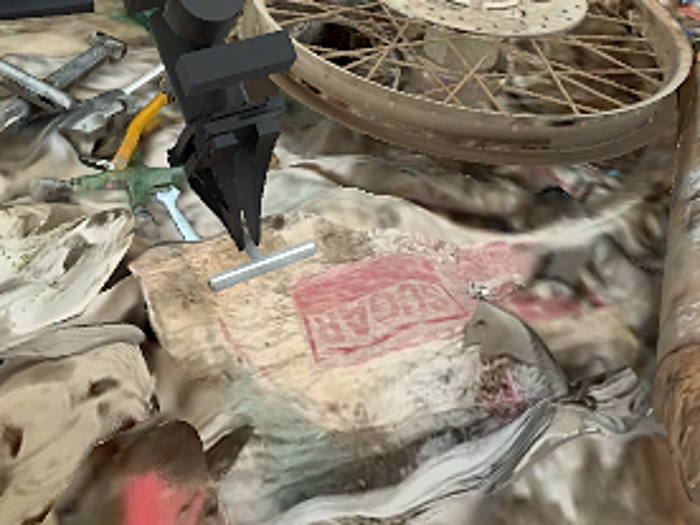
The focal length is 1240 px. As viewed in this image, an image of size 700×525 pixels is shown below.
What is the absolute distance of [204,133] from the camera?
100.4 centimetres

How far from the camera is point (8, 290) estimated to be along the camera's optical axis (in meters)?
1.088

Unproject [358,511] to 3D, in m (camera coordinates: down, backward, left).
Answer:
(0.200, -0.992, -0.007)

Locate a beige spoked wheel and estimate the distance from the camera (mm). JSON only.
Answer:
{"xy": [434, 54], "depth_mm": 1380}

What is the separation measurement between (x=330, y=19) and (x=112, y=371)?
54.5 cm

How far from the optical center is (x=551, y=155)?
123.1 cm

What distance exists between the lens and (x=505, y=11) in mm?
1331

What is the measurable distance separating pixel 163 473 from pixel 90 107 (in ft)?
1.507

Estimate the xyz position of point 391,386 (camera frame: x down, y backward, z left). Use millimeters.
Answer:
(107, -1064, -36)

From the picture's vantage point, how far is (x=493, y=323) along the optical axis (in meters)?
1.115

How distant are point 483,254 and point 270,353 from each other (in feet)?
0.808

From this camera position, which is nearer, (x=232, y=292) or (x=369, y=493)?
(x=369, y=493)

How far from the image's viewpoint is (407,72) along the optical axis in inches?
55.28

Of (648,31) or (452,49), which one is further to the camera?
(648,31)

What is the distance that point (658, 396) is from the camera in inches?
40.90

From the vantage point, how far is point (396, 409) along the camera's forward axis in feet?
3.461

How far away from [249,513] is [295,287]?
22.6cm

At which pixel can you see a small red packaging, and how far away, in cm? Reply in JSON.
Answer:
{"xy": [176, 480], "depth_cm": 99.1}

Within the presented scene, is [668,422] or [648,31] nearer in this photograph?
[668,422]
